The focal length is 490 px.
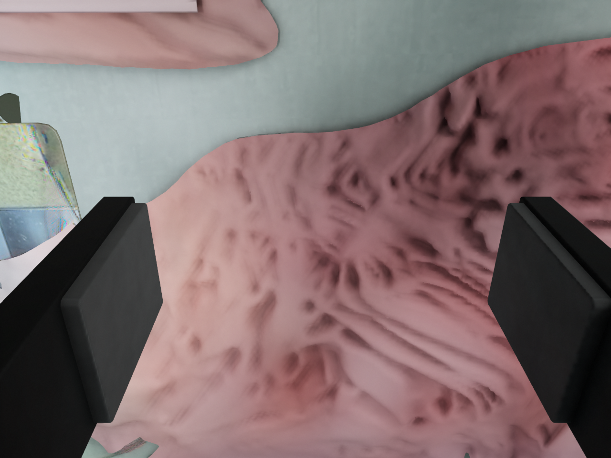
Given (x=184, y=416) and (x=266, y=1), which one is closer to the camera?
(x=266, y=1)

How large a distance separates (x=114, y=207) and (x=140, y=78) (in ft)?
0.744

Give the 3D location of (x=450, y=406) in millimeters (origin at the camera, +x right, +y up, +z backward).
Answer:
(112, -138, -383)

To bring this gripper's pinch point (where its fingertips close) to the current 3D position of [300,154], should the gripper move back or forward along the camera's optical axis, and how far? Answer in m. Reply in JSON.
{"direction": "forward", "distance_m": 0.202}

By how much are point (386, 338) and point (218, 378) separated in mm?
130

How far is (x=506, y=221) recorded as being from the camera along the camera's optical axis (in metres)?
0.107

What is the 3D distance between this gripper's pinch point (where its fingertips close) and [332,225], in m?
0.204

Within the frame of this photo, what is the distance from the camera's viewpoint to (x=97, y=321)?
0.266ft

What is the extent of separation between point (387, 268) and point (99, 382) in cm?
26.0

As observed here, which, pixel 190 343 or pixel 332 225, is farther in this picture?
pixel 190 343

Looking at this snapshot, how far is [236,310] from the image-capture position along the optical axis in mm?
334

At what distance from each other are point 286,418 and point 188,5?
29.5 centimetres

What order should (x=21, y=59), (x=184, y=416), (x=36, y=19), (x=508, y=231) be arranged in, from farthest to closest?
1. (x=184, y=416)
2. (x=21, y=59)
3. (x=36, y=19)
4. (x=508, y=231)

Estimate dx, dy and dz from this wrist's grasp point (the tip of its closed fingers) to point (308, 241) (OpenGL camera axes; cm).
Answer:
(-0.3, -0.2, -21.1)

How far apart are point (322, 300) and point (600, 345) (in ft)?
0.831

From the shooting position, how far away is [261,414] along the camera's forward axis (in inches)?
15.68

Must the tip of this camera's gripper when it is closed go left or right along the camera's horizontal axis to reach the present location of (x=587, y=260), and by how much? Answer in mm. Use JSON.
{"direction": "right", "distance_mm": 43}

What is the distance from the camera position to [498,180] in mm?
294

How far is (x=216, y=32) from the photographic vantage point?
0.276m

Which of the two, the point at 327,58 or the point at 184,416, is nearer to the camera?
the point at 327,58

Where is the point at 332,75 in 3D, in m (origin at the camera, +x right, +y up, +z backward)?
(0.016, 0.093, -0.300)

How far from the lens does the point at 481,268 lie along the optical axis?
0.319 m

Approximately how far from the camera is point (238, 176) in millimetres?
323

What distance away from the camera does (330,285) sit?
1.076ft

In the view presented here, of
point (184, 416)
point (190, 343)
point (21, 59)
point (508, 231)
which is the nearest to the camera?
point (508, 231)

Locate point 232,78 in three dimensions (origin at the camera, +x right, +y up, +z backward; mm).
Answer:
(-44, 92, -301)

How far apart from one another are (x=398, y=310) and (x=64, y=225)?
9.41 inches
